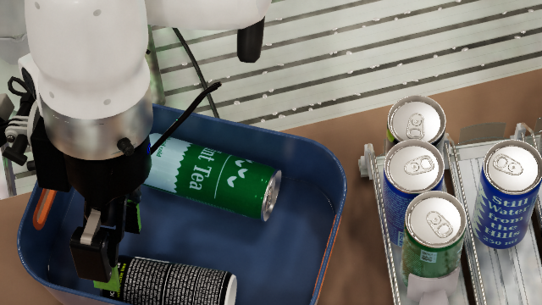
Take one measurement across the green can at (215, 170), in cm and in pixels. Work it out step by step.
True size ≈ 5.2 cm
Endpoints: (205, 204), (221, 151)
Size in the image = sqrt((221 - 205)^2 + (204 - 151)^2) = 55 px
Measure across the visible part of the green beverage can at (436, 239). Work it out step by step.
True size ≈ 5.2 cm
Endpoints: (403, 237), (463, 242)
Size in the image = sqrt((463 - 403)^2 + (242 - 237)^2) = 60 px
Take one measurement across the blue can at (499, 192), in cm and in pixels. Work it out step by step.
True size ≈ 5.2 cm
Endpoints: (477, 188), (536, 200)
Size in the image = sqrt((536 - 477)^2 + (200 - 188)^2) = 60 px
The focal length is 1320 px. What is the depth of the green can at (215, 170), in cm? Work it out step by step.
Distance from the camera = focal length * true size / size in the image = 1320 * 5.2 / 55 = 124.8 cm
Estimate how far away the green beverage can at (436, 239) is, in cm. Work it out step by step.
Distance from the camera = focal length * true size / size in the image = 1320 * 5.2 / 60 = 114.4 cm
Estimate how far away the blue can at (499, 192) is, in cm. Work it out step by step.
Distance from the camera = focal length * true size / size in the image = 1320 * 5.2 / 60 = 114.4 cm
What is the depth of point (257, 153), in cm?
127.3
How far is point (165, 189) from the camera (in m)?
1.265
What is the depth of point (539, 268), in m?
1.237
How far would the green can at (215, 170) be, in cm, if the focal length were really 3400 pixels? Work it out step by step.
Distance from the camera = focal length * true size / size in the image = 3400 * 5.2 / 55 = 321.5 cm
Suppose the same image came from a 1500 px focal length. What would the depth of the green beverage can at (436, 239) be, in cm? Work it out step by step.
Distance from the camera = focal length * true size / size in the image = 1500 * 5.2 / 60 = 130.0 cm
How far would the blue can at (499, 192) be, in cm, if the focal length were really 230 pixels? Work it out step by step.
Distance from the camera = focal length * true size / size in the image = 230 * 5.2 / 60 = 19.9 cm
